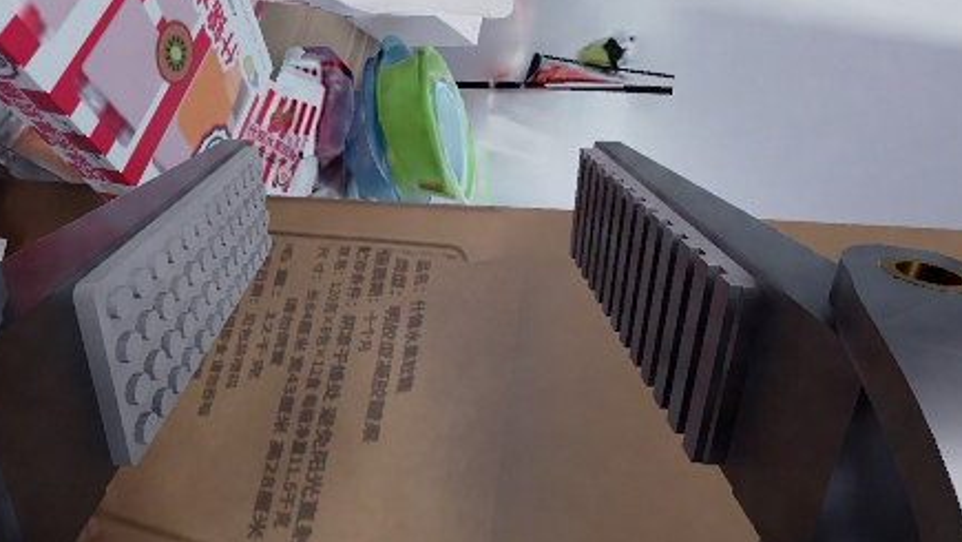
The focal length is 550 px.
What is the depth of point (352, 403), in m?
0.30
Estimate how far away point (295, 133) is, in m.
0.85
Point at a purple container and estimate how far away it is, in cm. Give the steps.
Location: (315, 85)
Opposite edges: (315, 46), (315, 156)
Apparent size = 156 - 46 = 110 px
Actual size ≈ 17.5 cm
Depth = focal length · actual size / apparent size = 550 · 17.5 / 110 = 87.5 cm
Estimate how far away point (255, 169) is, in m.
0.10
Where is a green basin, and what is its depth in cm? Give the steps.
Location: (419, 74)
Opposite edges: (404, 60), (451, 199)
Apparent size = √((451 - 404)² + (199 - 60)²) = 147 px
Actual size ≈ 23.7 cm
Depth = focal length · actual size / apparent size = 550 · 23.7 / 147 = 88.7 cm
